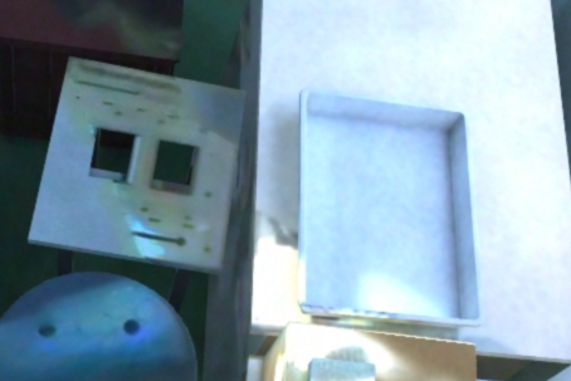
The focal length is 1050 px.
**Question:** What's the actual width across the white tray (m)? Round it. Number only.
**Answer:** 0.3

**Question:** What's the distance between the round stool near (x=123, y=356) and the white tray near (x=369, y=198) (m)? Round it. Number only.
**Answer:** 0.5

